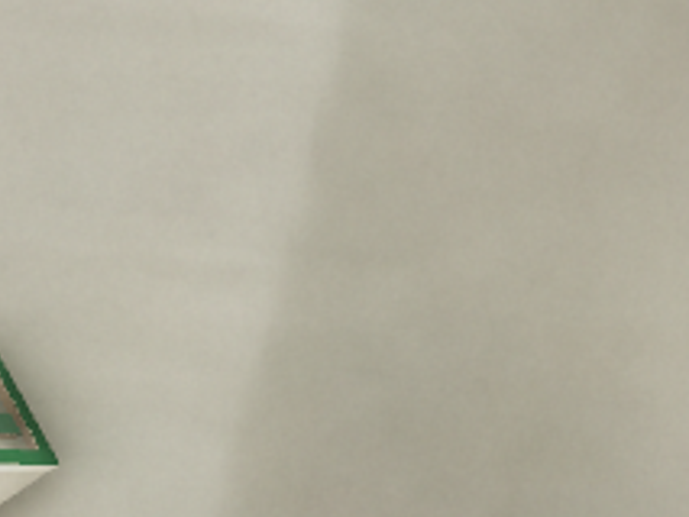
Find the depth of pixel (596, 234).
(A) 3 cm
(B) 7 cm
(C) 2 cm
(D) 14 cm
D
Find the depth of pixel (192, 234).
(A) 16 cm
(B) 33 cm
A
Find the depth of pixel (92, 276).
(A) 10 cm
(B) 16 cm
B
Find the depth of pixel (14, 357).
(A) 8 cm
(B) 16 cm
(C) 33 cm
B
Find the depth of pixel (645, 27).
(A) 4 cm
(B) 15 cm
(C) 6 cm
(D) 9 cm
B
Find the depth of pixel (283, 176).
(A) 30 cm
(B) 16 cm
B
